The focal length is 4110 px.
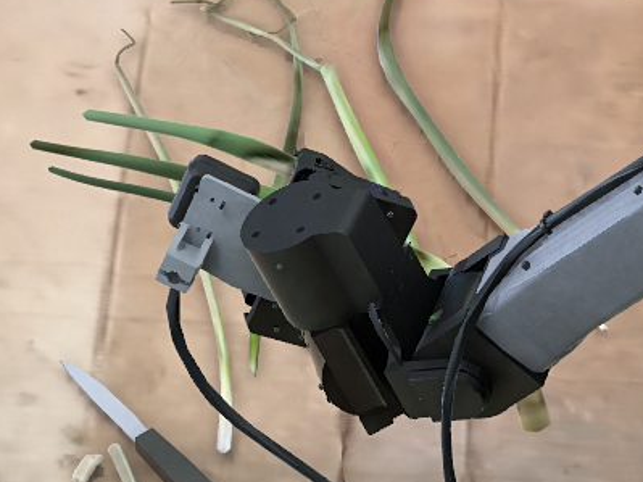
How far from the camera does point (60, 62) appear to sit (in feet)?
9.047

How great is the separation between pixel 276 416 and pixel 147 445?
0.086m

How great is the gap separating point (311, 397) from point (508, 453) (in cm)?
12.9

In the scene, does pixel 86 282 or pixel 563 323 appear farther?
pixel 86 282

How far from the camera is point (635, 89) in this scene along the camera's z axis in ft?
8.973

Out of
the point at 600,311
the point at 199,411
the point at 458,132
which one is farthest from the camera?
the point at 458,132

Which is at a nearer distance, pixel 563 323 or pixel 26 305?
pixel 563 323

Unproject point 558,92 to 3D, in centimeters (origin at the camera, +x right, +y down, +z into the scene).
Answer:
(15.8, -9.9, 273.5)

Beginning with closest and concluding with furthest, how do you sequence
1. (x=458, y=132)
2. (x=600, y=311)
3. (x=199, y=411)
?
(x=600, y=311) < (x=199, y=411) < (x=458, y=132)

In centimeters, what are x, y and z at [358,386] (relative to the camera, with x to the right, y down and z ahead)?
(2.0, 7.8, 221.4)

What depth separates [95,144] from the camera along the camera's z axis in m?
2.701

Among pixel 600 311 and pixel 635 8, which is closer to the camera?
pixel 600 311

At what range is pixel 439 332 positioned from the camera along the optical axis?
7.089 feet

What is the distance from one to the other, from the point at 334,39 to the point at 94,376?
344 millimetres

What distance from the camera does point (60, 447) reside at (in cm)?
251.4

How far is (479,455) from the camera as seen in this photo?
2.508 metres

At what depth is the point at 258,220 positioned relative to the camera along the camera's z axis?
2192 millimetres

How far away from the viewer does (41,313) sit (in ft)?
8.510

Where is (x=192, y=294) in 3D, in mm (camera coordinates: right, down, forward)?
(-82, 34, 2604)

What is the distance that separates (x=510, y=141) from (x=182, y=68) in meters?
0.228

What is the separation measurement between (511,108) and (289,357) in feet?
0.889

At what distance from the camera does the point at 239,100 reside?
272.9 cm

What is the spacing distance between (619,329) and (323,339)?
43.2cm
